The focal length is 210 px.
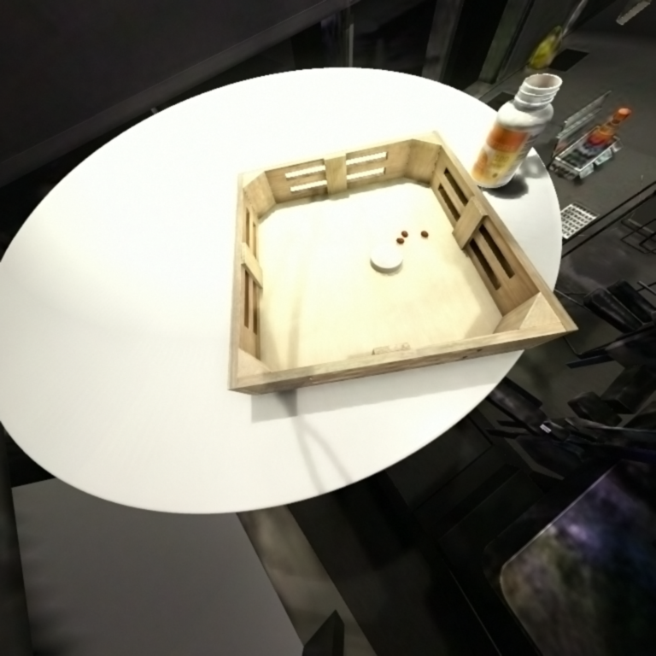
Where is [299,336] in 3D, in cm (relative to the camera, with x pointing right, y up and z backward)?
(-3.2, -1.0, -23.5)

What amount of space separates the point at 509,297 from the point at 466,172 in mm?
155

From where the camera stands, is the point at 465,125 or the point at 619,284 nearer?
the point at 619,284

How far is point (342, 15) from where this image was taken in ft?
3.415

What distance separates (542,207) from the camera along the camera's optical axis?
0.274 meters

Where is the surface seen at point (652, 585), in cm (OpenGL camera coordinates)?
(25.5, -20.3, -16.3)

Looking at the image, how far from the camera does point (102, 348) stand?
0.261 m

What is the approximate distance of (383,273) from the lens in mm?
256

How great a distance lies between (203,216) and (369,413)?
15.34 inches

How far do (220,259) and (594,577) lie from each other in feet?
1.630

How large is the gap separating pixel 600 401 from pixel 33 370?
0.683 m

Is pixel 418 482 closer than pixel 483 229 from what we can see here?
No

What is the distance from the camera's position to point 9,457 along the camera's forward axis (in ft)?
1.520

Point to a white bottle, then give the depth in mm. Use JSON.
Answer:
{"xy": [529, 125], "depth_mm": 231}

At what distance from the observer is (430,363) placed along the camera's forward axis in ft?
0.652

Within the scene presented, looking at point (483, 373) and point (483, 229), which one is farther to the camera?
point (483, 229)

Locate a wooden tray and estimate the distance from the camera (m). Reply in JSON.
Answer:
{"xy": [338, 333], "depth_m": 0.231}

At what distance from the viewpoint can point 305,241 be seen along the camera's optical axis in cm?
29.2

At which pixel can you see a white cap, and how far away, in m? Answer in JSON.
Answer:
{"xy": [379, 260], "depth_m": 0.252}

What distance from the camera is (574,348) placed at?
117.5cm
